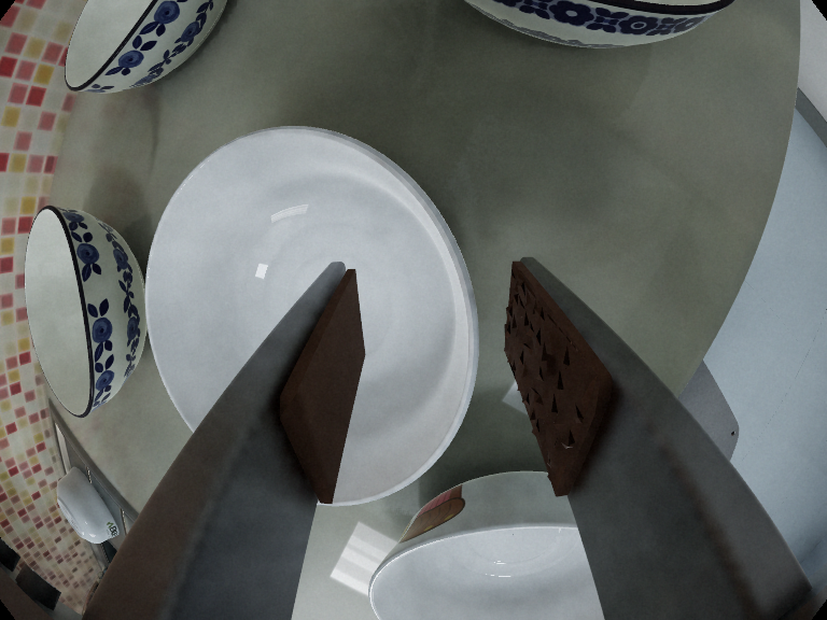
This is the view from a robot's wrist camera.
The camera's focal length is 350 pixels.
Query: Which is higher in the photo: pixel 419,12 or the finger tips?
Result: Pixel 419,12.
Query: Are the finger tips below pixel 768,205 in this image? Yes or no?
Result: Yes.
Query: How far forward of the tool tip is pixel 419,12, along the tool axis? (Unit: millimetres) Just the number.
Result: 111
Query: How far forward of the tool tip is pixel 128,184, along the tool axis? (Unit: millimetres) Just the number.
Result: 137
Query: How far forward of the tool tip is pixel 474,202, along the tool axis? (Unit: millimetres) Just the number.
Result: 78
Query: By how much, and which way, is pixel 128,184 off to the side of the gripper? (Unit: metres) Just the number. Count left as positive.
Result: +0.229
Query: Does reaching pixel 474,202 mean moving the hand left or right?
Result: right
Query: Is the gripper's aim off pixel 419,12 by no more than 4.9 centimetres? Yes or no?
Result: No.
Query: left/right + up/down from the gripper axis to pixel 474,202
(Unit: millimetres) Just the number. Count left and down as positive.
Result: -21, -16
